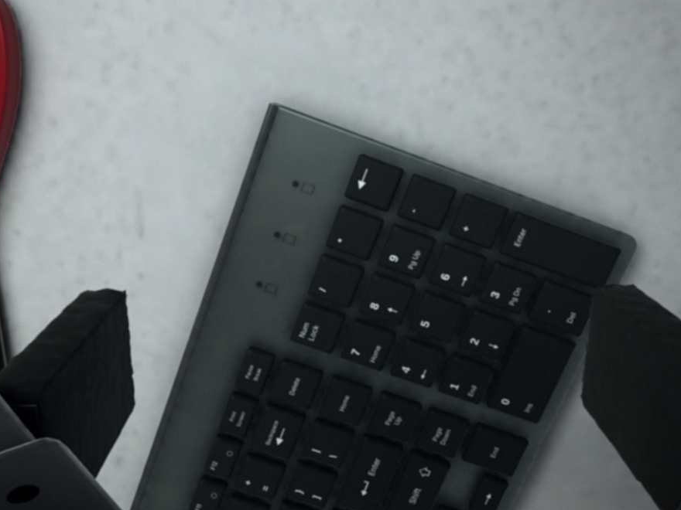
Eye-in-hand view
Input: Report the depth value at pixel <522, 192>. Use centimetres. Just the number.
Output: 25
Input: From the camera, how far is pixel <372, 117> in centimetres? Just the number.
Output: 25
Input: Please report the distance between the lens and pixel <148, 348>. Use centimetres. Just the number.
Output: 27
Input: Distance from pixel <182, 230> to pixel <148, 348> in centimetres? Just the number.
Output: 5
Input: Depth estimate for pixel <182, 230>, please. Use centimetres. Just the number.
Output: 26
